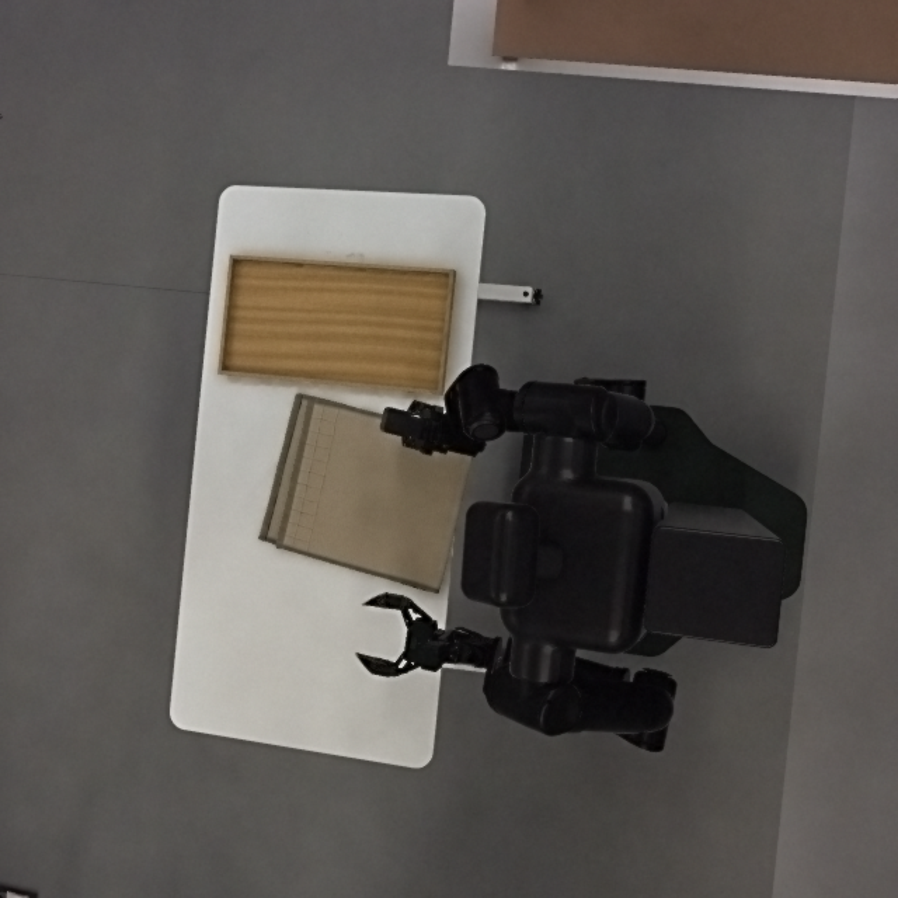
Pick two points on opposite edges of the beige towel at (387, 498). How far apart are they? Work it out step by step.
Real span ≈ 41.3 cm
Opposite edges: (276, 468), (458, 517)
Span in pixels = √((458 - 276)² + (517 - 468)²) = 188 px
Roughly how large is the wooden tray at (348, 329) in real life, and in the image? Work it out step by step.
Real span ≈ 47.7 cm
Opposite edges: (230, 312), (443, 332)
Span in pixels = √((443 - 230)² + (332 - 312)²) = 214 px
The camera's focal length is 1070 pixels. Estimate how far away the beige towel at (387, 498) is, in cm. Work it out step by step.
Depth = focal length · real span / span in pixels = 1070 · 41.3 / 188 = 235.1 cm
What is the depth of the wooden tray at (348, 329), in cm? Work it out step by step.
Depth = focal length · real span / span in pixels = 1070 · 47.7 / 214 = 238.5 cm
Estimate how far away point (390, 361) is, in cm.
225.7
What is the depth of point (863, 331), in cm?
279.3
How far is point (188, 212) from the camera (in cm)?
324.2
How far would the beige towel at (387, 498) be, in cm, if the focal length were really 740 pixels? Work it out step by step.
Depth = focal length · real span / span in pixels = 740 · 41.3 / 188 = 162.6 cm
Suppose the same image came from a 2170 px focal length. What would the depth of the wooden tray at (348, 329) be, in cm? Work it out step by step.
Depth = focal length · real span / span in pixels = 2170 · 47.7 / 214 = 483.7 cm
